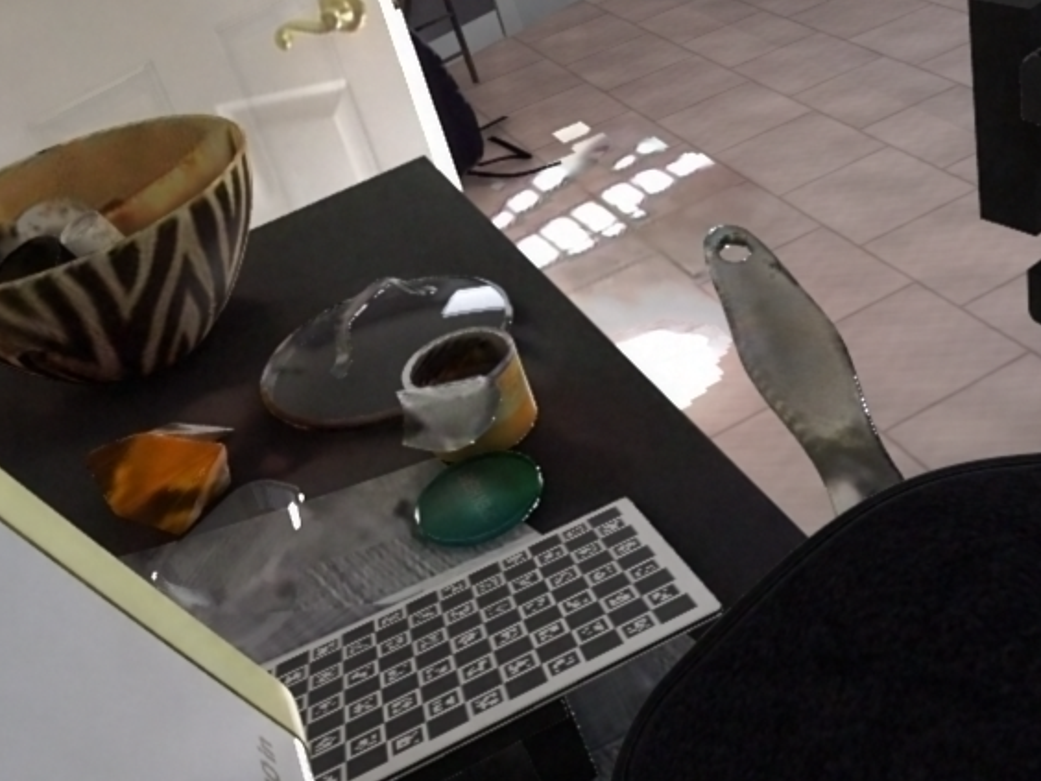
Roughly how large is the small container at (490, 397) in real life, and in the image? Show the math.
Actual span ~ 9.1 cm
Opposite edges: (402, 407), (525, 380)
Apparent span = sqrt((525 - 402)**2 + (407 - 380)**2) = 126 px
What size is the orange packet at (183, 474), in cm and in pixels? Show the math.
Actual span ~ 8.5 cm
Opposite edges: (107, 500), (226, 461)
Apparent span = sqrt((226 - 107)**2 + (500 - 461)**2) = 125 px
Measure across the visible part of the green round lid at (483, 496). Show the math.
Actual span ~ 8.7 cm
Opposite edges: (415, 519), (540, 478)
Apparent span = sqrt((540 - 415)**2 + (519 - 478)**2) = 132 px
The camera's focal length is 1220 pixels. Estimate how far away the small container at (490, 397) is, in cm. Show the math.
Distance = focal length * actual span / apparent span = 1220 * 9.1 / 126 = 88.1 cm
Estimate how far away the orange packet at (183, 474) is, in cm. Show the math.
Distance = focal length * actual span / apparent span = 1220 * 8.5 / 125 = 83.0 cm
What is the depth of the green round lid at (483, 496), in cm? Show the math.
Distance = focal length * actual span / apparent span = 1220 * 8.7 / 132 = 80.4 cm
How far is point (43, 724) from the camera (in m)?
0.201
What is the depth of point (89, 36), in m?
1.667
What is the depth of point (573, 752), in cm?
59.7
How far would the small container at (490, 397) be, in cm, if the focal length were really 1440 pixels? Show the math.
Distance = focal length * actual span / apparent span = 1440 * 9.1 / 126 = 104.0 cm
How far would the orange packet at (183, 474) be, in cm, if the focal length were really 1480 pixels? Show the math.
Distance = focal length * actual span / apparent span = 1480 * 8.5 / 125 = 100.6 cm
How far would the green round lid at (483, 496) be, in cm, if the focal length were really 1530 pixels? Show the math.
Distance = focal length * actual span / apparent span = 1530 * 8.7 / 132 = 100.8 cm
